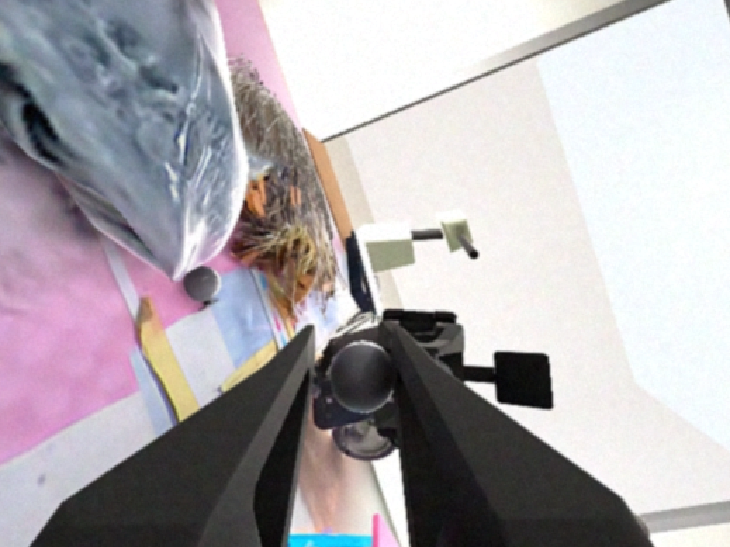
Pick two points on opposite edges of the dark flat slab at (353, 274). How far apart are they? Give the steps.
Actual span ~ 13.8 cm
Edge pixels: (346, 245), (363, 313)
Span in pixels = sqrt((363 - 346)**2 + (313 - 245)**2) = 70 px
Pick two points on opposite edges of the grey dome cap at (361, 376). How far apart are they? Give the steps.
Actual span ~ 2.6 cm
Edge pixels: (319, 388), (392, 368)
Span in pixels = sqrt((392 - 319)**2 + (388 - 368)**2) = 76 px
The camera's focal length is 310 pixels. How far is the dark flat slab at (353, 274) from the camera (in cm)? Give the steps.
Depth = focal length * actual span / span in pixels = 310 * 13.8 / 70 = 61.1 cm
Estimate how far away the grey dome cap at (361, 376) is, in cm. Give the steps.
Depth = focal length * actual span / span in pixels = 310 * 2.6 / 76 = 10.6 cm
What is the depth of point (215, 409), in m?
0.057
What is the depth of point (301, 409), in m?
0.094
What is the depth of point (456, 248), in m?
1.320
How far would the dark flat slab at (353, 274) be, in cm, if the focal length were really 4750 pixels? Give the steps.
Depth = focal length * actual span / span in pixels = 4750 * 13.8 / 70 = 936.4 cm
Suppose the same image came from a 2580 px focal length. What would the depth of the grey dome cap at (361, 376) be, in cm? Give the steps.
Depth = focal length * actual span / span in pixels = 2580 * 2.6 / 76 = 88.3 cm
